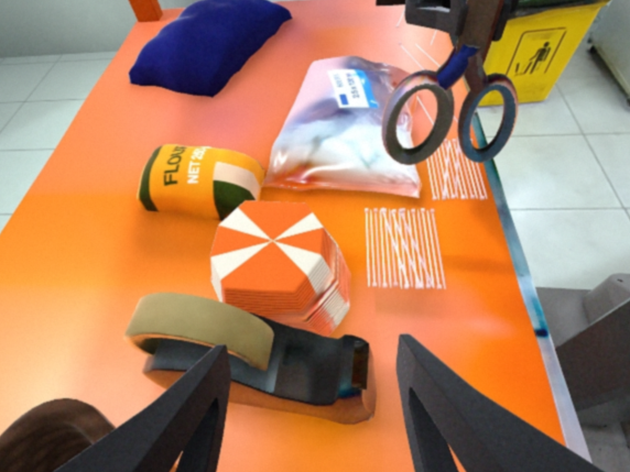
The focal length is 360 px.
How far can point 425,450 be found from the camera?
0.296ft

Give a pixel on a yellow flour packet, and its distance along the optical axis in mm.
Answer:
(204, 169), 404 mm

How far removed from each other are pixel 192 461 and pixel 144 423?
0.099 ft

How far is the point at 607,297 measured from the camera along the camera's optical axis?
80.8cm

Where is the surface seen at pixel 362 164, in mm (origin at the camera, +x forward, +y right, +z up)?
(422, 55, 83)

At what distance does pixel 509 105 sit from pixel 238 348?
22.1cm

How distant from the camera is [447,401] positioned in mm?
72

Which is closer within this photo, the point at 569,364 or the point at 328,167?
the point at 328,167

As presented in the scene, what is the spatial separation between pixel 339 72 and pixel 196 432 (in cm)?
48.8

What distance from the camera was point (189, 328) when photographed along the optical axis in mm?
220

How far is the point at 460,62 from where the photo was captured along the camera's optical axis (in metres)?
0.198

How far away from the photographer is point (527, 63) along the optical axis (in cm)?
151.1

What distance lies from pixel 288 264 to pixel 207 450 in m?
0.191

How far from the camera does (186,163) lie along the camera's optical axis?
41.0 cm

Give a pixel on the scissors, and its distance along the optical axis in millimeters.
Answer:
(475, 54), 194 millimeters

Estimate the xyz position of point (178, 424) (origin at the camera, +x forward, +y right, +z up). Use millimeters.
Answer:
(74, -28, -38)

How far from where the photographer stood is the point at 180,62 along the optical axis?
1.816 ft

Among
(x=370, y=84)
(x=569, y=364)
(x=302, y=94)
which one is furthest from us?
(x=569, y=364)

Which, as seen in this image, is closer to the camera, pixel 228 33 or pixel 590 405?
pixel 228 33
